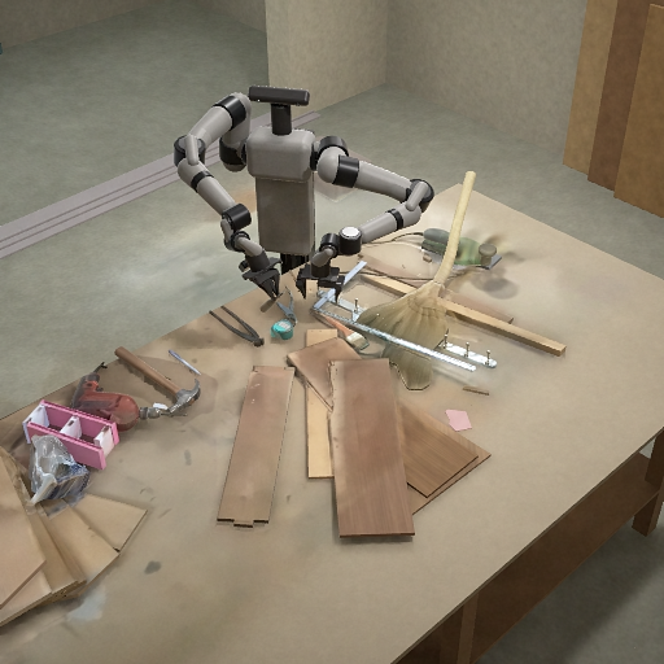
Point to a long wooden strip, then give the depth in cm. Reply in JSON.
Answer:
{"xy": [523, 336], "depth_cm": 282.6}

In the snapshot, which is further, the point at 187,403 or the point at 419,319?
the point at 419,319

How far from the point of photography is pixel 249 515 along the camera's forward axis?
2316mm

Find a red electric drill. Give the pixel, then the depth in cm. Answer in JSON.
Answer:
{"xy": [97, 403], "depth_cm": 254.4}

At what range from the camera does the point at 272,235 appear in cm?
310.2

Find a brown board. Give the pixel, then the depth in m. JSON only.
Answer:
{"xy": [449, 457], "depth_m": 2.455}

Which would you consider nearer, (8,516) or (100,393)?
(8,516)

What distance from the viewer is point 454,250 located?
3.021 metres

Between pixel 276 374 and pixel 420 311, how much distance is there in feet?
1.571

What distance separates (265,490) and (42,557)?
535 millimetres

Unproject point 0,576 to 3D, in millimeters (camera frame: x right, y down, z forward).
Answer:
(-711, 524, 2110)

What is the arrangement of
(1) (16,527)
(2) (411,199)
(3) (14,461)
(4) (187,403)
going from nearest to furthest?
1. (1) (16,527)
2. (3) (14,461)
3. (4) (187,403)
4. (2) (411,199)

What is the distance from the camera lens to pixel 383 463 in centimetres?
242.6

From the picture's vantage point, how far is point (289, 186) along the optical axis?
9.772ft

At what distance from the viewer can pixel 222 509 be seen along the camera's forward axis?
7.654 feet

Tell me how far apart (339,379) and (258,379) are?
222mm

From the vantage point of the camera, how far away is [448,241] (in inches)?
119.85

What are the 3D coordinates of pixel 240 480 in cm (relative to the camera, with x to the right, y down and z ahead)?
(-22.4, 36.3, 240.5)

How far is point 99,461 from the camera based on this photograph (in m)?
2.434

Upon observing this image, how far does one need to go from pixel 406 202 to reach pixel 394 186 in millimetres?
73
